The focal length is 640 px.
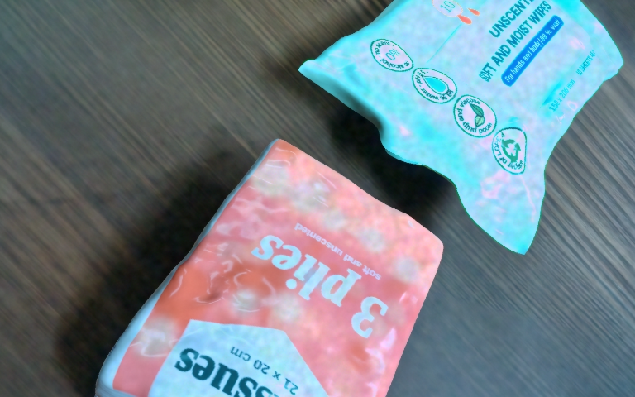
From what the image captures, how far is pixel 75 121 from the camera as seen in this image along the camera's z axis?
0.162m

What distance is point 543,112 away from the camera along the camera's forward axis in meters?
0.202

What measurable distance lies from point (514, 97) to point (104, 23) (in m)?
0.125

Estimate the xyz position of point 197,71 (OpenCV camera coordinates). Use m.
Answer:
(-0.035, -0.037, 0.186)

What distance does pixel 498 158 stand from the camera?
0.596ft

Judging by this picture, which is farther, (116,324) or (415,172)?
(415,172)

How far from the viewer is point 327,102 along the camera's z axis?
0.205 metres

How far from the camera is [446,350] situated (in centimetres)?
18.6

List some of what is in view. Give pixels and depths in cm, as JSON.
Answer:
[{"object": "wet wipes packet", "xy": [508, 96], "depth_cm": 19.7}]

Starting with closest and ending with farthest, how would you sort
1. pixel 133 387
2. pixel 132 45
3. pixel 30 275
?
pixel 133 387 < pixel 30 275 < pixel 132 45

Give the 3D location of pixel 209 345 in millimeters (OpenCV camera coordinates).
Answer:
(-21, 28, 123)

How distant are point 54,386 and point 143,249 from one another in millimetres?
37

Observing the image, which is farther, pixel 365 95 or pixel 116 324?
pixel 365 95

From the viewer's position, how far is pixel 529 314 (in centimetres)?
20.8

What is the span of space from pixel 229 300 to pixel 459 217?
0.348ft

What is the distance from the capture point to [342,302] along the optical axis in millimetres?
137

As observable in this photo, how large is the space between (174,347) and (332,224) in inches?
1.85

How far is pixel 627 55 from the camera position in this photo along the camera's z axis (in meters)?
0.310
